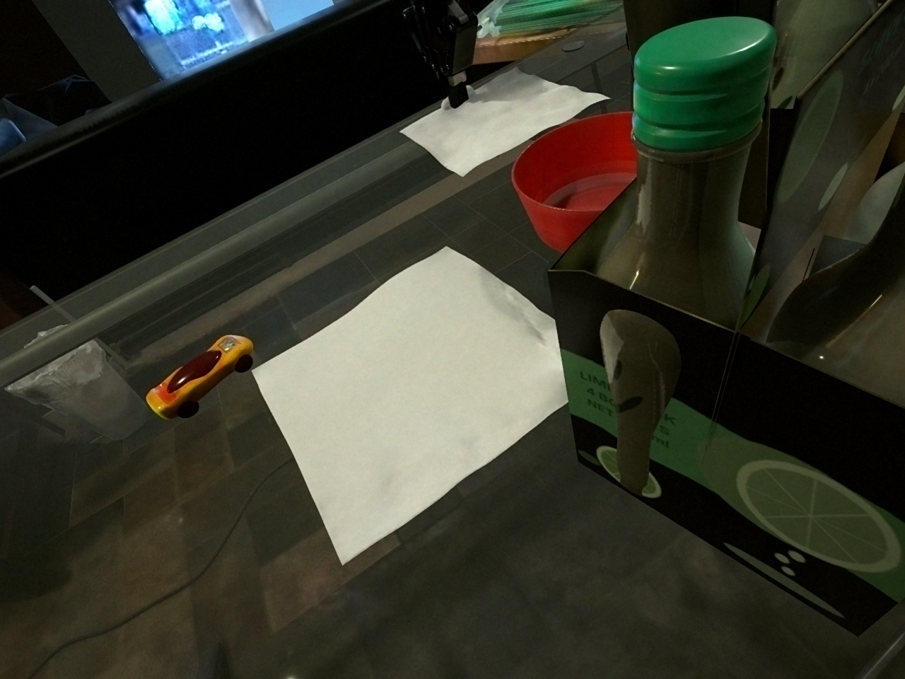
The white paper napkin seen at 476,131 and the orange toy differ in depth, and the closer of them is the orange toy.
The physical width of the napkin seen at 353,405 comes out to 164 mm.
